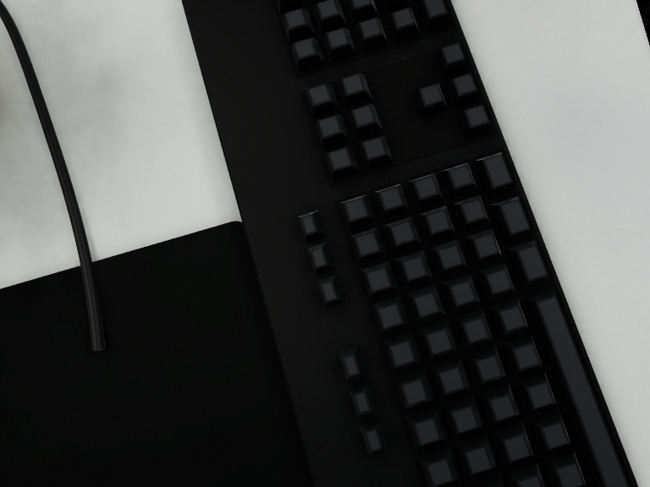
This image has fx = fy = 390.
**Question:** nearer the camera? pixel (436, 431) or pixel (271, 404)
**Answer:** pixel (436, 431)

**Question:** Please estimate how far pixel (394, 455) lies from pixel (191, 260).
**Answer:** 15.3 centimetres

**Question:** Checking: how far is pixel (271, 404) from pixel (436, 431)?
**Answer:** 8.8 centimetres

